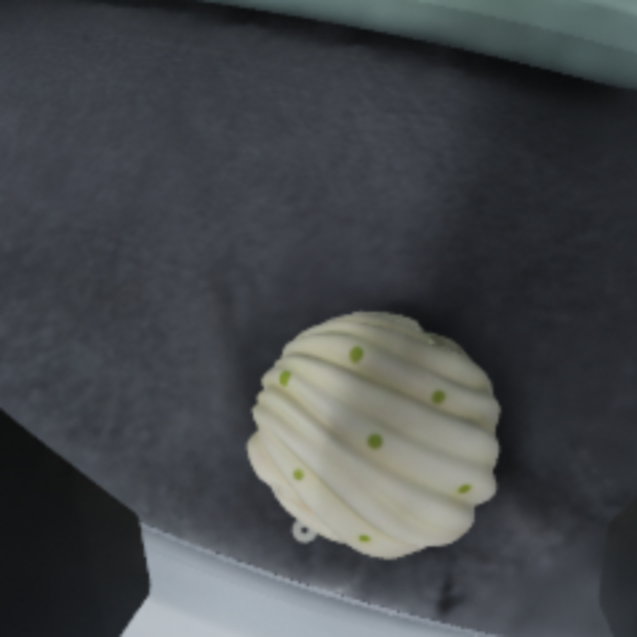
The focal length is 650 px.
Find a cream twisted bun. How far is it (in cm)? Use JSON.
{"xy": [403, 406], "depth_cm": 12.4}
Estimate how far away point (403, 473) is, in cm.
12.1
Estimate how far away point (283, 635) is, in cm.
13.6
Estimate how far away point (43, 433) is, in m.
0.15
